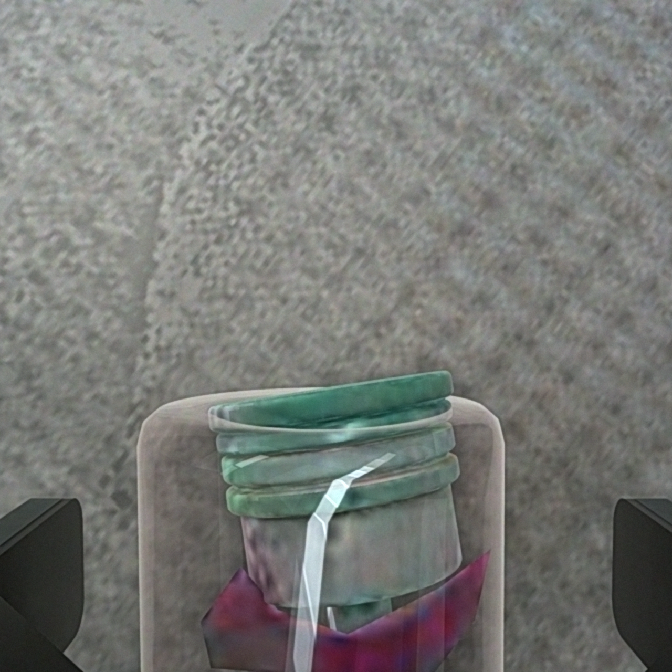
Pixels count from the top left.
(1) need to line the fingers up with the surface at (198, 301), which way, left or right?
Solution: left
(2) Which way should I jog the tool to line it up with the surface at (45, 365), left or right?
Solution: left
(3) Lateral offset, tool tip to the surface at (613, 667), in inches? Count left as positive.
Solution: -2.1
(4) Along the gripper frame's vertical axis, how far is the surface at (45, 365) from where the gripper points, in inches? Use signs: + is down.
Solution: -1.1
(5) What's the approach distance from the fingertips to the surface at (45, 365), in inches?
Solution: 1.0
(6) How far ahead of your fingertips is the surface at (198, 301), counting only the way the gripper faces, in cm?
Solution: 2.4
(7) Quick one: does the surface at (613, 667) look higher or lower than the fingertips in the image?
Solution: lower
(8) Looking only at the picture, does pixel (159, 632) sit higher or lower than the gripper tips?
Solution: lower
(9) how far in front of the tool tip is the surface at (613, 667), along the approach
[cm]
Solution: 2.5
